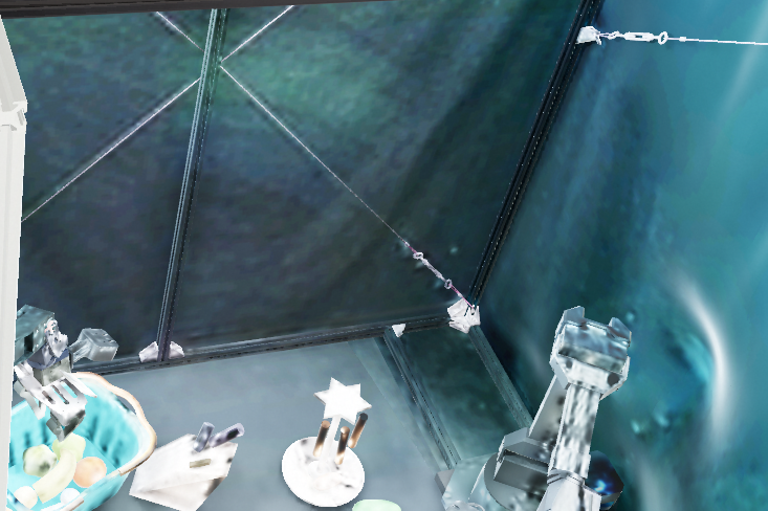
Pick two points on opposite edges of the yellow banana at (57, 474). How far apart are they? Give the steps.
True span ≈ 8.6 cm
Edges: (39, 498), (73, 454)
Span in the image = √((73 − 39)² + (498 − 454)²) = 56 px
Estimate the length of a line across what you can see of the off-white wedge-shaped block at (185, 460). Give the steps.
True span ≈ 11.9 cm
Edges: (171, 507), (193, 434)
Span in the image = √((193 − 171)² + (507 − 434)²) = 76 px
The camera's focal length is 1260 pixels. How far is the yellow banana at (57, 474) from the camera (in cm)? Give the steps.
Distance = focal length × true span / span in the image = 1260 × 8.6 / 56 = 193.5 cm
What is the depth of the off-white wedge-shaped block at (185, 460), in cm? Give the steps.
Distance = focal length × true span / span in the image = 1260 × 11.9 / 76 = 197.3 cm
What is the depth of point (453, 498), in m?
2.041
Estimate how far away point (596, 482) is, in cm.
205.5
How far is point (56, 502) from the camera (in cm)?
195.8
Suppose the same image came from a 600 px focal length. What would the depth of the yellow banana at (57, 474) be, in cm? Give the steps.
Distance = focal length × true span / span in the image = 600 × 8.6 / 56 = 92.1 cm
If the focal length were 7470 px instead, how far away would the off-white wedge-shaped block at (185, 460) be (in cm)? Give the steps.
Distance = focal length × true span / span in the image = 7470 × 11.9 / 76 = 1169.6 cm
